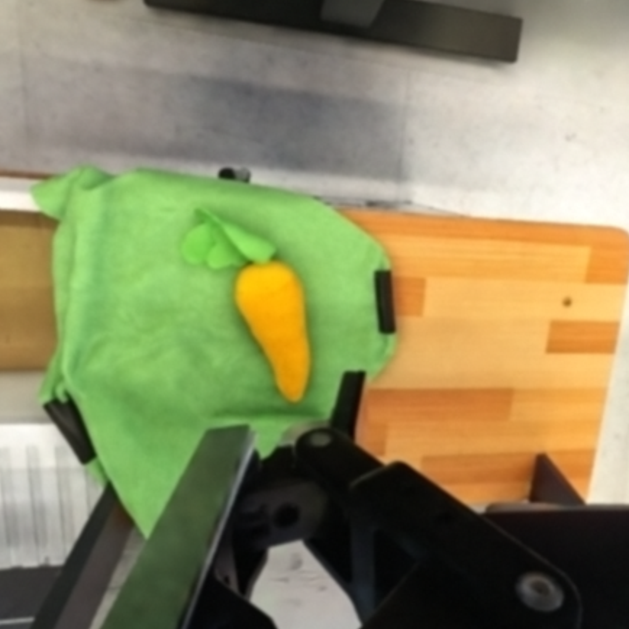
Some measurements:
camera-to-carrot plush toy @ (261,283) distance - 32.5 cm
the spot at (39,526) depth - 41.1 cm
depth reading for the spot at (447,406) - 39.7 cm
depth reading for the spot at (52,560) - 41.7 cm
